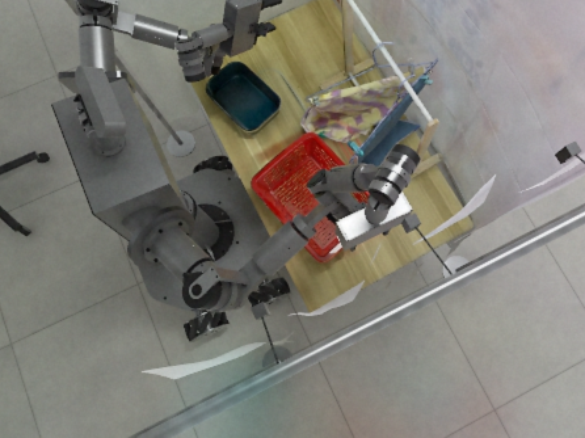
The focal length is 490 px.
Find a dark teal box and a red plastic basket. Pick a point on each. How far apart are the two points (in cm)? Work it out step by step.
Dark teal box: at (231, 96), depth ≈ 168.9 cm
Red plastic basket: at (327, 155), depth ≈ 154.4 cm
Offset across the image ≈ 39.9 cm
Depth offset = 168.9 − 154.4 = 14.5 cm
Total distance = √(offset across the image² + depth offset²) = √(39.9² + 14.5²) = 42.5 cm
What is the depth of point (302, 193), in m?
1.60
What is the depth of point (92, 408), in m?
2.11
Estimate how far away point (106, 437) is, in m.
2.08
